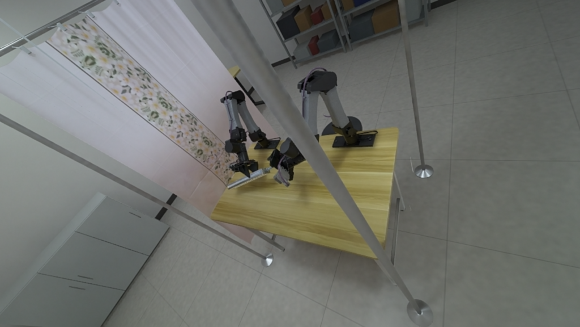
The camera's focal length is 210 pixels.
nearer of the spot at pixel <427, 142> and the aluminium post at <256, 175>	aluminium post at <256, 175>
the spot at pixel <360, 310> distance to camera (meters)	1.22
proximity winner the spot at pixel <557, 225> vs the spot at pixel <196, 285>	spot at pixel <557, 225>
camera depth of the spot at pixel <345, 217> (meters)	0.83
the spot at pixel <240, 271> camera depth (meters)	1.81
measured depth of the spot at pixel <355, 101> (meters)	2.45
direct distance the aluminium post at <256, 175>–the spot at pixel <345, 217> (meters)	0.50
